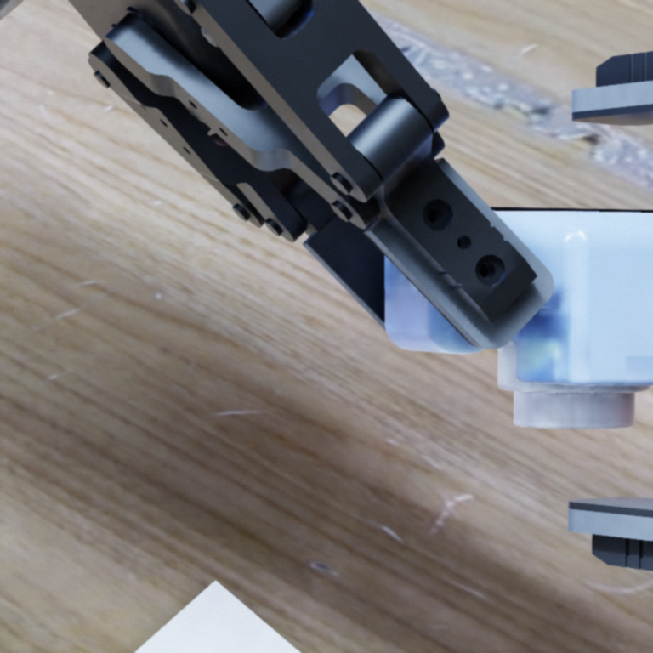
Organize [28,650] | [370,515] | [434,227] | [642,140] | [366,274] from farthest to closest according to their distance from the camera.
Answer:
[642,140] > [370,515] > [28,650] > [366,274] > [434,227]

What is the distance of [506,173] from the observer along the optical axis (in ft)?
2.399

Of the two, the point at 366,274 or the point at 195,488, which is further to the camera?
the point at 195,488

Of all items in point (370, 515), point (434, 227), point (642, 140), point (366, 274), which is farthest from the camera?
point (642, 140)

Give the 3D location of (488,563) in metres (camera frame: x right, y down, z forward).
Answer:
(0.047, 0.069, 0.610)

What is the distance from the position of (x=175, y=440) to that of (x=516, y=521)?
4.16 inches

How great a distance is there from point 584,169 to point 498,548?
0.175 metres

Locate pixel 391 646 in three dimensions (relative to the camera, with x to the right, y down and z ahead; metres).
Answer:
(0.018, 0.089, 0.587)

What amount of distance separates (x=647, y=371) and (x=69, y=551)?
0.216 m

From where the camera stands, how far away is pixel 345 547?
0.611 m

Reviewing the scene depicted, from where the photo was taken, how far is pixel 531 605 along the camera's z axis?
1.968ft

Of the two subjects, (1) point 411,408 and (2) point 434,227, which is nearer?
(2) point 434,227

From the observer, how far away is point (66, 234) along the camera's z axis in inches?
27.50

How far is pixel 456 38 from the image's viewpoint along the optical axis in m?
0.784

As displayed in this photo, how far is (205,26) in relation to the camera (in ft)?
1.323

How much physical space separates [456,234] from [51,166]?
0.316m

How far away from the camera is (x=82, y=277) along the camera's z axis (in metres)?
0.684

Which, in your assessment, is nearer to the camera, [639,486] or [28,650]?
[28,650]

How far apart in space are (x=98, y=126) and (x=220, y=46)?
0.338 m

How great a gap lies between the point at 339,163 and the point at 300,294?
278mm

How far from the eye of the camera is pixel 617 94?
45.8cm

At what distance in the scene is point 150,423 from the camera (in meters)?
0.641

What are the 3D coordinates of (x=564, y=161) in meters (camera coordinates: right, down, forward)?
(0.083, -0.058, 0.737)
